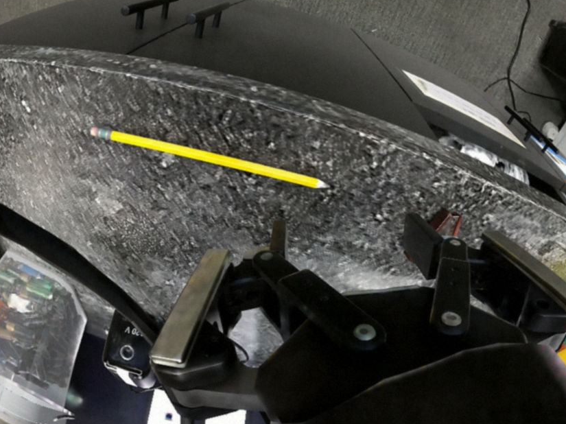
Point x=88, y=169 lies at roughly twenty-two centimetres from the camera.
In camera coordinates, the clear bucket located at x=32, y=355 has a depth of twenty-seven centimetres.
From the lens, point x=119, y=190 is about twenty-four centimetres away.
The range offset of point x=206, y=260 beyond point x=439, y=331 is four centimetres.
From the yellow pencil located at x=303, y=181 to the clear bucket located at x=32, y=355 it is forty-two centimetres.
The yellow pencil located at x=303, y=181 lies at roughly twenty-one centimetres from the camera.
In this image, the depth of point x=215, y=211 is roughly twenty-five centimetres.
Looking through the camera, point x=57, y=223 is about twenty-eight centimetres away.
